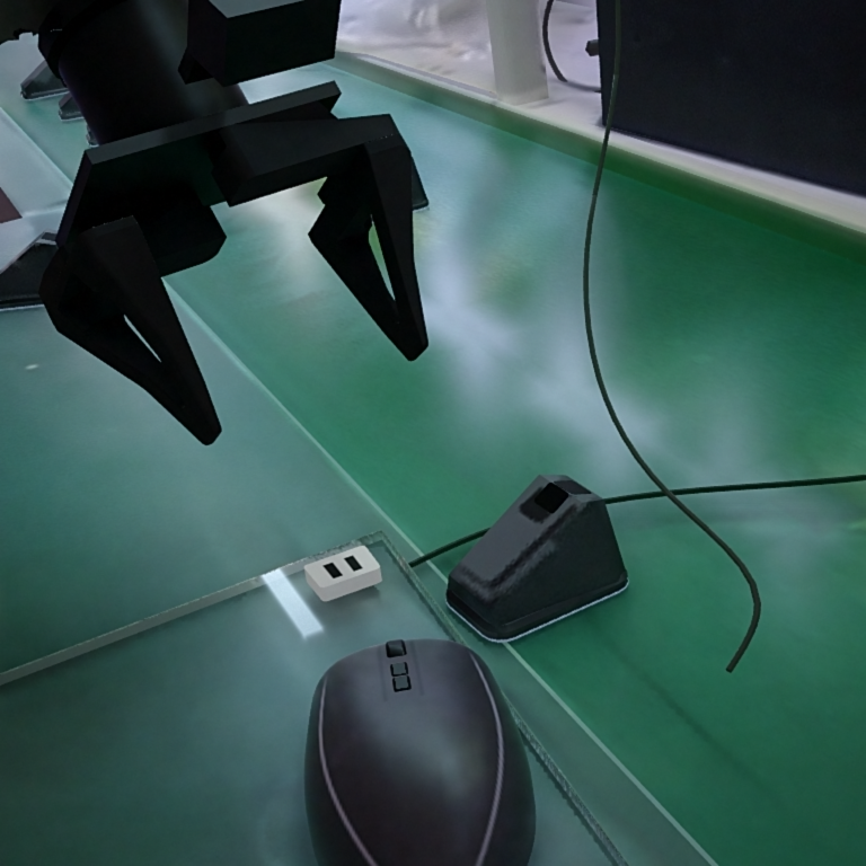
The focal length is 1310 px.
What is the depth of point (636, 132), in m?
1.047
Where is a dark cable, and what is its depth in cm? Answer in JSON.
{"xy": [722, 544], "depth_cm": 44.2}
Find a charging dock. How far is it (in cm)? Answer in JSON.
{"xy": [515, 560], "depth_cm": 52.0}
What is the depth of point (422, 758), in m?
0.397
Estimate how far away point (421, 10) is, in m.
1.442
